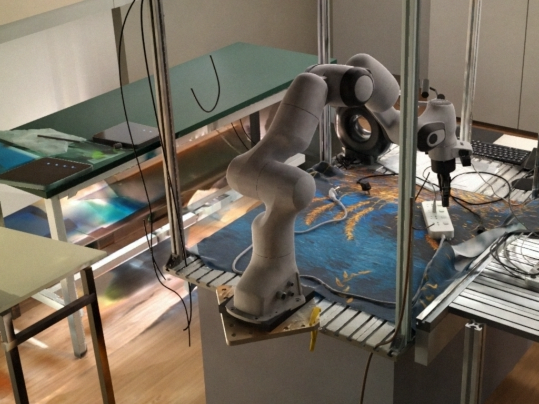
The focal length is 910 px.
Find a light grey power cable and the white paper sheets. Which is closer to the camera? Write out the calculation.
Light grey power cable: at (343, 293), depth ~ 250.9 cm
White paper sheets: at (464, 182), depth ~ 311.3 cm
Depths: 250.9 < 311.3
Answer: light grey power cable
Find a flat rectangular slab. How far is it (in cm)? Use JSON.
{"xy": [47, 168], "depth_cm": 334.3}
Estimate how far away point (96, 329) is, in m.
3.04
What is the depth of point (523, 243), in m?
2.59
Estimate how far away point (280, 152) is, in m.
2.33
